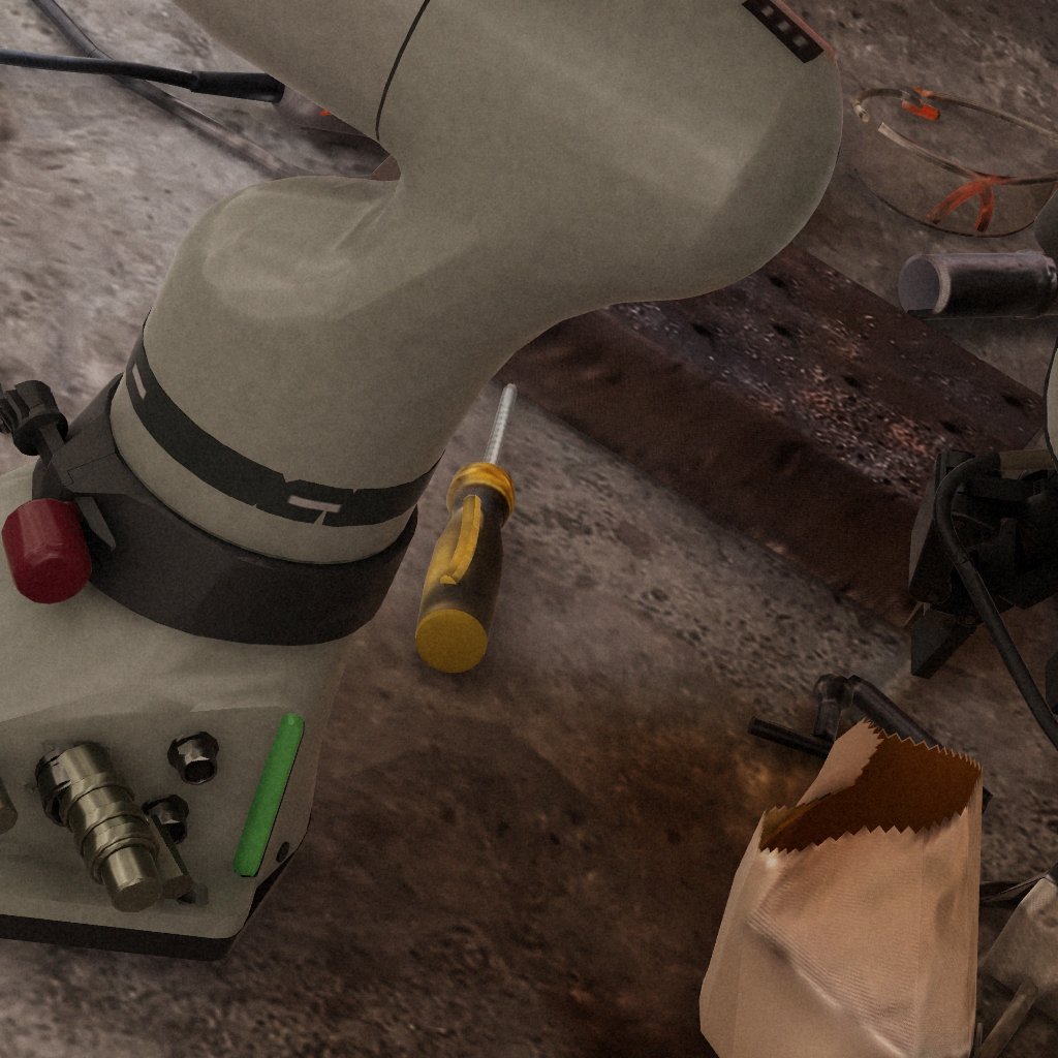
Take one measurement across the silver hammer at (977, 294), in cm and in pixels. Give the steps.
Actual size: about 3.2 cm
Endpoints: (977, 253), (978, 318)
Size in the image = sqrt((978 - 977)^2 + (318 - 253)^2) = 65 px
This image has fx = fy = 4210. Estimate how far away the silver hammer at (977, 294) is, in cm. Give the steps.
Depth = focal length * actual size / size in the image = 4210 * 3.2 / 65 = 207.3 cm
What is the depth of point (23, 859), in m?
1.445
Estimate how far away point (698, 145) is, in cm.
128.6
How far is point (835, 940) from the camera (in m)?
1.525
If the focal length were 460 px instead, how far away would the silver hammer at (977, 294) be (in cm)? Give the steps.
Depth = focal length * actual size / size in the image = 460 * 3.2 / 65 = 22.6 cm
